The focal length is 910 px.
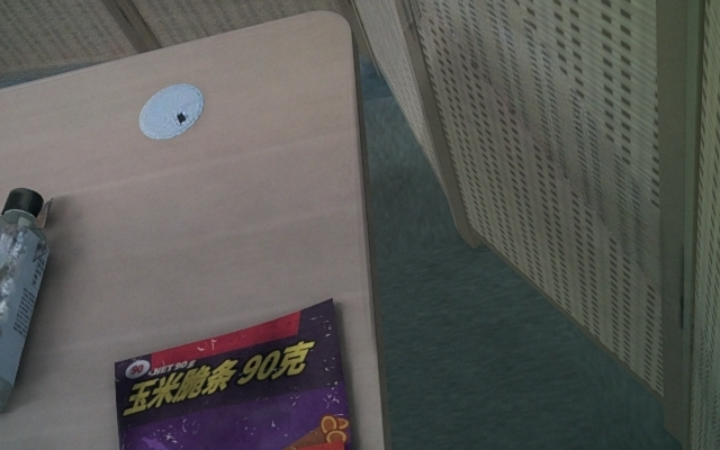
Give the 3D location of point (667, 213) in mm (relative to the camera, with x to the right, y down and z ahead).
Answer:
(302, -12, 895)

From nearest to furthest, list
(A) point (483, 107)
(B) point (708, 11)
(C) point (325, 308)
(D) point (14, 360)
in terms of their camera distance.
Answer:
1. (B) point (708, 11)
2. (C) point (325, 308)
3. (D) point (14, 360)
4. (A) point (483, 107)

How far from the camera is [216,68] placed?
982mm

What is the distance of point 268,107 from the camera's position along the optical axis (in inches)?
36.50

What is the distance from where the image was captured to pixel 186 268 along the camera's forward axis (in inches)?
33.15

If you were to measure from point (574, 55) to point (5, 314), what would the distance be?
0.57 meters

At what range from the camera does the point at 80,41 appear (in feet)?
6.63

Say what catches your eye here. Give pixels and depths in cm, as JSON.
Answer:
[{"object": "light blue round disc", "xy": [186, 108], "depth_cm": 95.6}]

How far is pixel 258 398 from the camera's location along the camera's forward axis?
720 millimetres

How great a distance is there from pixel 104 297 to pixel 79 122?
24.2 cm

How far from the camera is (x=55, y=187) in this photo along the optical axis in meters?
0.95

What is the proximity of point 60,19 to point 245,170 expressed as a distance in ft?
4.17

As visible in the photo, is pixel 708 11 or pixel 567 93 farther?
pixel 567 93

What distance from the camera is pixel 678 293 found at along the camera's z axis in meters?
1.00

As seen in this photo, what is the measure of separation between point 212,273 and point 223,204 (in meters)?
0.08

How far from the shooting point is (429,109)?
1.35 m

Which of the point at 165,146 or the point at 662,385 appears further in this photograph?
the point at 662,385

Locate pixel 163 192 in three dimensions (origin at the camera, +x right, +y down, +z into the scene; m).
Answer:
(-0.195, -0.032, 0.903)
